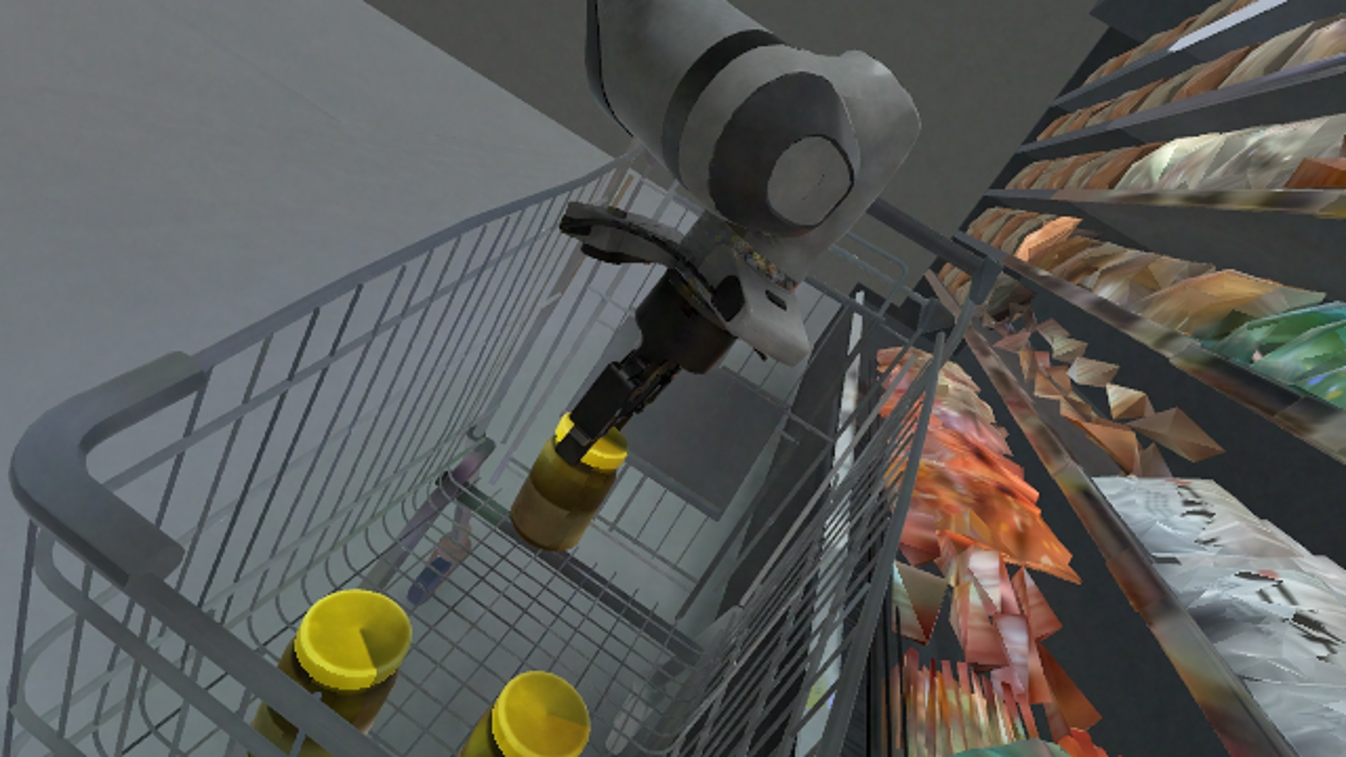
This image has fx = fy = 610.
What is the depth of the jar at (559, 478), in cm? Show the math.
Actual size ≈ 6.5 cm
Edges: (534, 464), (602, 502)
Size in the image = √((602 - 534)² + (502 - 464)²) = 78 px
Depth = focal length · actual size / size in the image = 610 · 6.5 / 78 = 50.8 cm
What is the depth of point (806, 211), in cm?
35.2
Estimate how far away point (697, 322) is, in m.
0.43
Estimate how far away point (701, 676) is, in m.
0.67
